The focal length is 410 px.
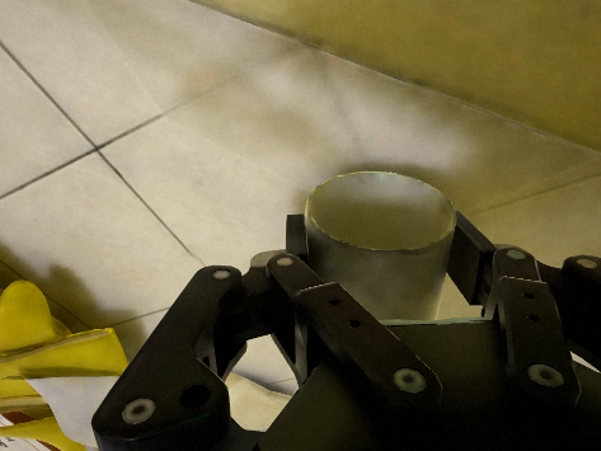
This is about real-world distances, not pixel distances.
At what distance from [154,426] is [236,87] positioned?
134 millimetres

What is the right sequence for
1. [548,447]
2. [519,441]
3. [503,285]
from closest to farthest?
[548,447]
[519,441]
[503,285]

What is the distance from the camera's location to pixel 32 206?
0.710ft

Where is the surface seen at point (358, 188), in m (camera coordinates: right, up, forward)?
(0.025, 0.016, 0.175)

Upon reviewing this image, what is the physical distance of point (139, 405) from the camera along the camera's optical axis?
0.075 m

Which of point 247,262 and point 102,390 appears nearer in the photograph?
point 247,262

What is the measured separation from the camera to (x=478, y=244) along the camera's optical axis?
0.138 metres

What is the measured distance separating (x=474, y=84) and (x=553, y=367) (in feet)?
0.385

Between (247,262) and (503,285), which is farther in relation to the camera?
(247,262)

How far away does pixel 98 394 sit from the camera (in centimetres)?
26.4

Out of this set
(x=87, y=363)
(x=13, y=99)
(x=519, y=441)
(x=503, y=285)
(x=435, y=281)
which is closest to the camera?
(x=519, y=441)

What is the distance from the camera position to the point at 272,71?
0.164 meters

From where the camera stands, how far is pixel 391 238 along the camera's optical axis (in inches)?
7.50

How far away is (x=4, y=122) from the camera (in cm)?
18.5

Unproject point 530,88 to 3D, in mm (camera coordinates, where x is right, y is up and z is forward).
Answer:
(89, 53, 159)

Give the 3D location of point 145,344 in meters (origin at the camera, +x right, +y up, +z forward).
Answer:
(-0.034, -0.026, 0.091)

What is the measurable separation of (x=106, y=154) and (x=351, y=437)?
0.564 feet

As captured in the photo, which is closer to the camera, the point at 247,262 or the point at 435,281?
the point at 435,281

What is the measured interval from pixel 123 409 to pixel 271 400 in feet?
0.866

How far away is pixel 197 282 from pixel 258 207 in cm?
9.9

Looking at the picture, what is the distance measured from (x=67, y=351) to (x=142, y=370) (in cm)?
20.0

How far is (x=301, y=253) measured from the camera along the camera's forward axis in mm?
133

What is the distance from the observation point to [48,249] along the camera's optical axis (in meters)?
0.237
